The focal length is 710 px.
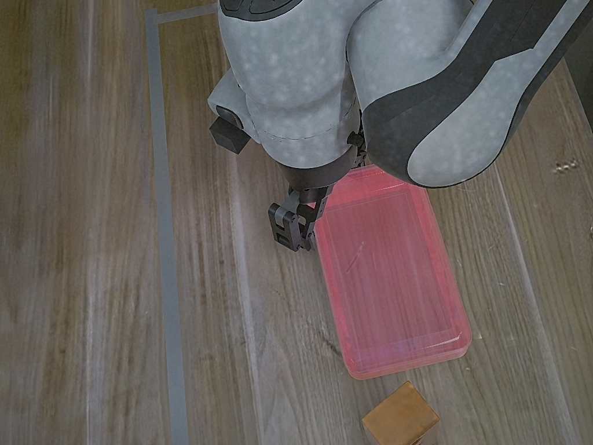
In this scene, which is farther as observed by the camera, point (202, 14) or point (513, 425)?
point (202, 14)

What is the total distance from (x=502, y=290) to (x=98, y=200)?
45.7 cm

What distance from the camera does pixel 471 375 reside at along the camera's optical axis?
0.675 m

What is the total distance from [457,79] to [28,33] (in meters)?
0.727

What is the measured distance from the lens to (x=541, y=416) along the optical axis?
2.132 ft

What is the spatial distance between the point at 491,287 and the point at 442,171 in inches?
11.31

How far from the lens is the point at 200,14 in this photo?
92.4cm

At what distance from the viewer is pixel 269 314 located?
2.400 feet

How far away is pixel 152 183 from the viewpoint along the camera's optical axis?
82.2 centimetres

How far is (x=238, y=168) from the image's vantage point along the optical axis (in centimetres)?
81.3

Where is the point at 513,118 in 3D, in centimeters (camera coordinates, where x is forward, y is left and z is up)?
(44.4, -13.5, 6.5)

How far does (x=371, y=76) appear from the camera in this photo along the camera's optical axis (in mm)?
467

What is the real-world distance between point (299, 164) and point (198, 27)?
1.330 feet

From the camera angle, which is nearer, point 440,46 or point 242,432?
point 440,46

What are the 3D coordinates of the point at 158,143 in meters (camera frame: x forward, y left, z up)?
(0.845, 0.163, 0.094)

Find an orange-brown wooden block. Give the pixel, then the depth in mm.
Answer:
[386,428], 566 mm

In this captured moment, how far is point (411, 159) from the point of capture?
0.452m

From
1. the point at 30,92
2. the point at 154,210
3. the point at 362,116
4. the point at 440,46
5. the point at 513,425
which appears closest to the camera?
the point at 440,46
